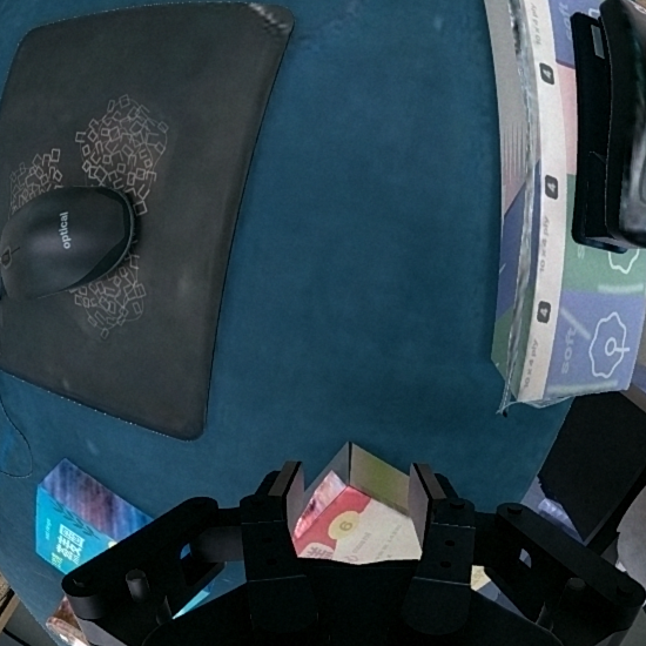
Question: Fingertips to the point at (325, 472), what's the distance? Say it as you would aloud.
Answer: eight centimetres

Question: what correction lines the end effector up with the point at (85, 401)? horizontal and vertical
Say it as you would aloud.
Answer: left by twenty centimetres / up by two centimetres

Question: Q: how far are the fingertips from the point at (236, 214)? Say it as you would aloud.
Answer: fifteen centimetres

Question: The point at (85, 401) — how far ahead of the fingertips along the approach axis? Say it as you would aloud.
Answer: seven centimetres

